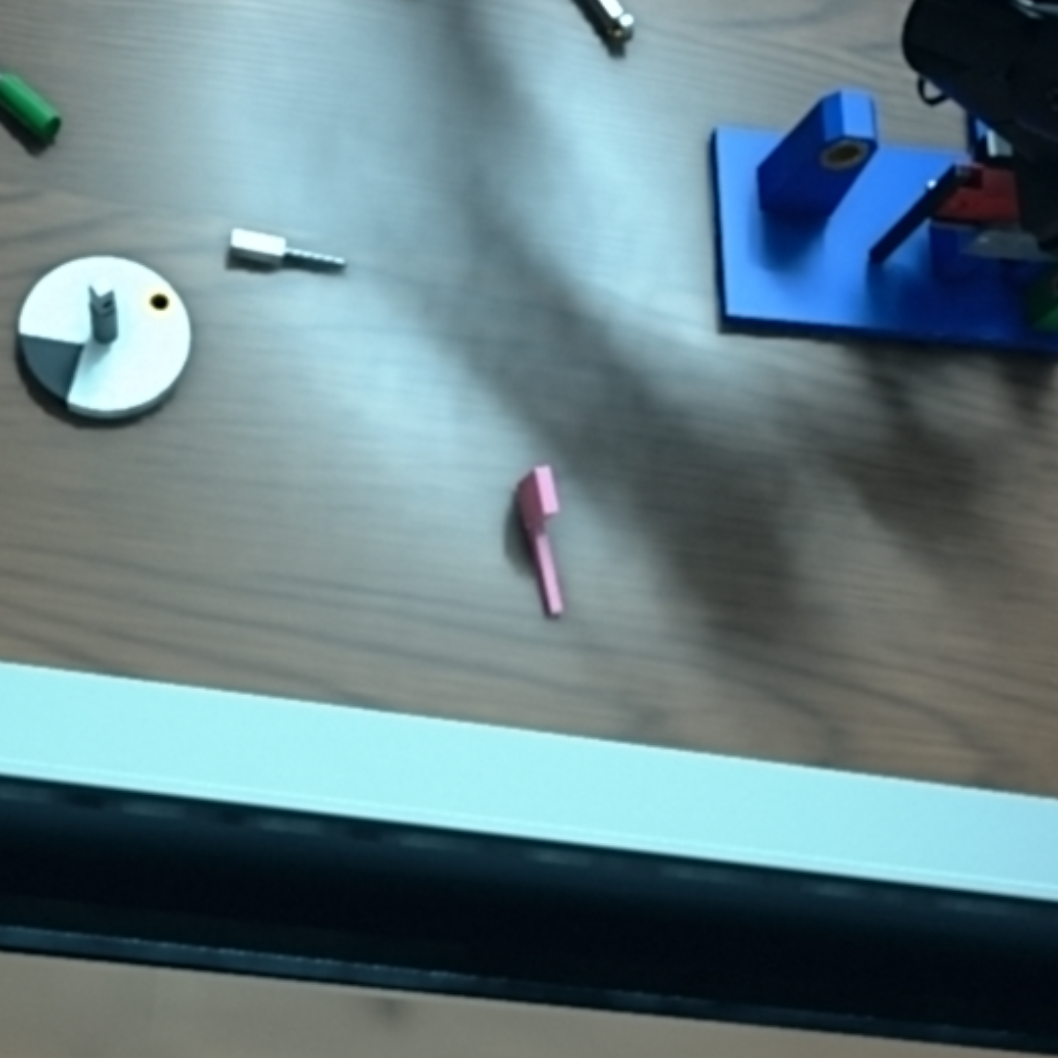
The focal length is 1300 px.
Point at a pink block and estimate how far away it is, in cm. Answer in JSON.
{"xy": [534, 487], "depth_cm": 66.0}
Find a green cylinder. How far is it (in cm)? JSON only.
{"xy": [27, 103], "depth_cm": 68.3}
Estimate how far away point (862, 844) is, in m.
0.264
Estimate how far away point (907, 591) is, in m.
0.710
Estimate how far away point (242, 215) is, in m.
0.704
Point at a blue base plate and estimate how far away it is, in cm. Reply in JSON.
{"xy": [848, 221], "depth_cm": 74.9}
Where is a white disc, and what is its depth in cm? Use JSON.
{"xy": [105, 333], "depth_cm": 65.2}
